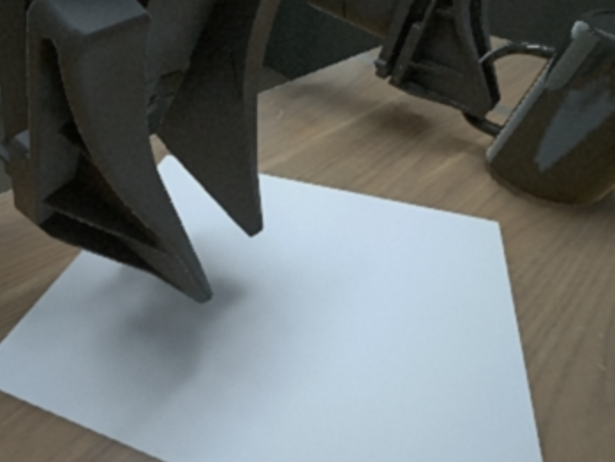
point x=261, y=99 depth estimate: 38.4 centimetres.
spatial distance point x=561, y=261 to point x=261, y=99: 31.2 centimetres.
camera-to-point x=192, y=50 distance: 13.3 centimetres.
